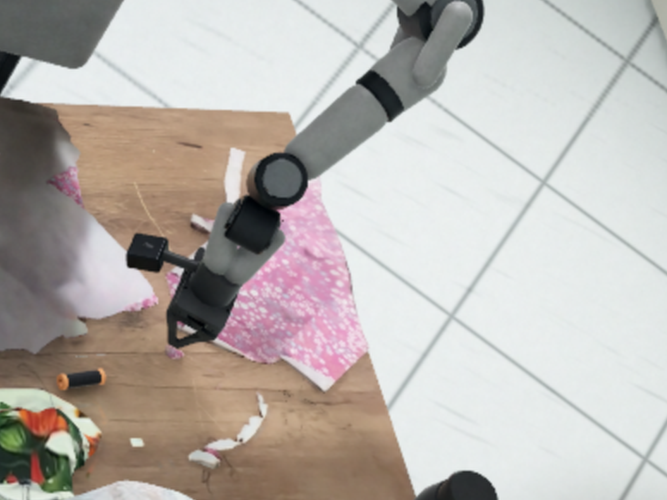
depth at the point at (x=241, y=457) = 3.98 metres
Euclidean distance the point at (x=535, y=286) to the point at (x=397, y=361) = 0.35 metres
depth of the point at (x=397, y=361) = 5.27 metres
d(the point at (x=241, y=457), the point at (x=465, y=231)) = 1.58 metres
